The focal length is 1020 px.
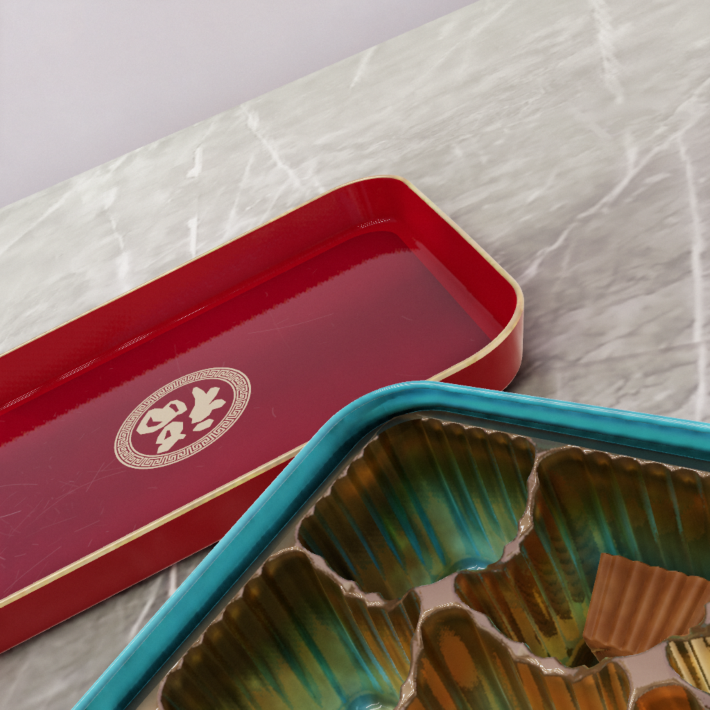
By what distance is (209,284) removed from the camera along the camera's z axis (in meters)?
0.439

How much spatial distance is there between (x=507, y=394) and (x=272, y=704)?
84 millimetres

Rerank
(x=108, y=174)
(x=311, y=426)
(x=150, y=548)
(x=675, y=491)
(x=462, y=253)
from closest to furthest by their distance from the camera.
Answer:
(x=675, y=491) → (x=150, y=548) → (x=311, y=426) → (x=462, y=253) → (x=108, y=174)

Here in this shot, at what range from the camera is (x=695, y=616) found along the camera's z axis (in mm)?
194

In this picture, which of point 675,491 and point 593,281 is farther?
point 593,281

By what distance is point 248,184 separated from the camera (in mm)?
548

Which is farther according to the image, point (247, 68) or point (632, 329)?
point (247, 68)

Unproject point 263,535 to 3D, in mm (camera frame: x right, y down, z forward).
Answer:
(-20, 40, 224)

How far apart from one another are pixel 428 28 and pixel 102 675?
53.8 centimetres

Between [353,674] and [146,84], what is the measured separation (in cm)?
51.2

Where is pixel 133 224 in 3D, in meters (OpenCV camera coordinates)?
(-0.124, -0.073, 0.568)

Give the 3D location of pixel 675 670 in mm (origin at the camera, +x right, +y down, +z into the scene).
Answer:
(51, 51, 163)

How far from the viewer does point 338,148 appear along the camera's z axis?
54.0 cm

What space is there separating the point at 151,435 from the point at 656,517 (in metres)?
0.215

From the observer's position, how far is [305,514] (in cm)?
22.3

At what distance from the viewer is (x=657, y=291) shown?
32.9cm

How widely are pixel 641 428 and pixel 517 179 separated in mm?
249

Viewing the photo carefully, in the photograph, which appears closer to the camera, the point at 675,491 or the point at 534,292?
the point at 675,491

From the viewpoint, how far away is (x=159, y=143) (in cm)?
67.3

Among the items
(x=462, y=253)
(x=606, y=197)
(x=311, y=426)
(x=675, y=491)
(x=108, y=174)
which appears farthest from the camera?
(x=108, y=174)

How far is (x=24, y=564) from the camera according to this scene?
1.104 feet

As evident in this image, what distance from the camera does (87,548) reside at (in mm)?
330
